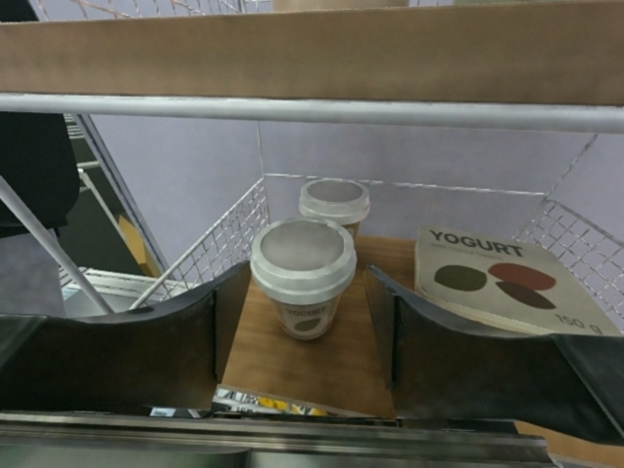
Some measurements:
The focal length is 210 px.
- How far is the surface at [438, 232] laterally from where the fingertips are? (in millimeters)
- right: 120 millimeters
- How far away from the viewer does the surface at [263, 0] sit? (in millimeters)
- 157 millimeters
- What is the depth gap between the gripper fingertips and the surface at [358, 205], along the approach direction only? (in millimeters)
- 55 millimeters
- How much left-right adjustment before the fingers are lined up with the surface at [358, 205]? (in millimeters)
- right: 39 millimeters
